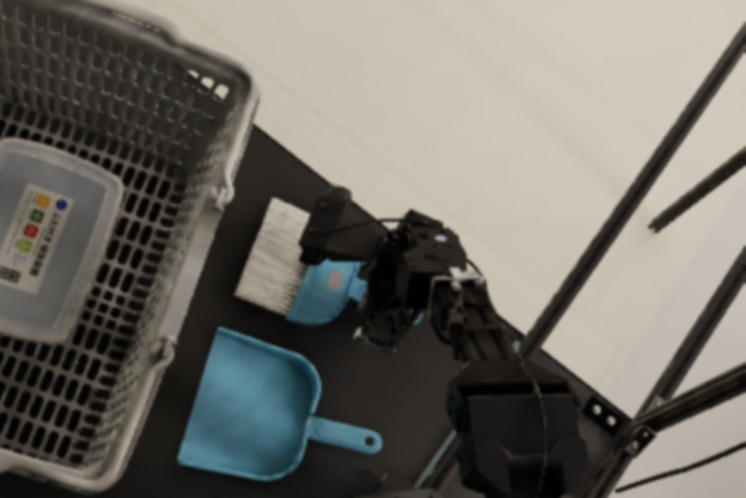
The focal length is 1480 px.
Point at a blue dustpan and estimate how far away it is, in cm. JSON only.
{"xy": [245, 413], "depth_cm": 161.4}
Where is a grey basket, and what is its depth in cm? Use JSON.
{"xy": [147, 377], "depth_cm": 135.4}
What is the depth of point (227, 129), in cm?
148.7
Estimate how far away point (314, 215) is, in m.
1.53
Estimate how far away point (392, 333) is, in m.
1.57
